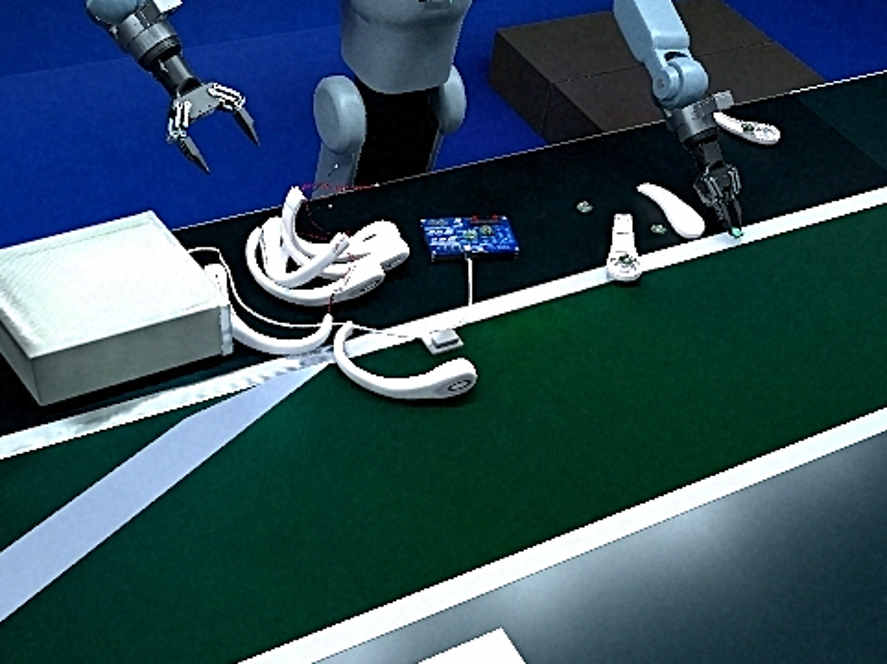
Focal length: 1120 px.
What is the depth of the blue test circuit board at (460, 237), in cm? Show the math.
True size ≈ 17.0 cm
Edge pixels: (424, 239), (514, 236)
Apparent size = √((514 - 424)² + (239 - 236)²) = 90 px
Distance = focal length · true size / apparent size = 1120 · 17.0 / 90 = 211.6 cm
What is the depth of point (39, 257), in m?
1.730
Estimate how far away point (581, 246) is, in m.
2.109
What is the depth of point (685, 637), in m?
1.561
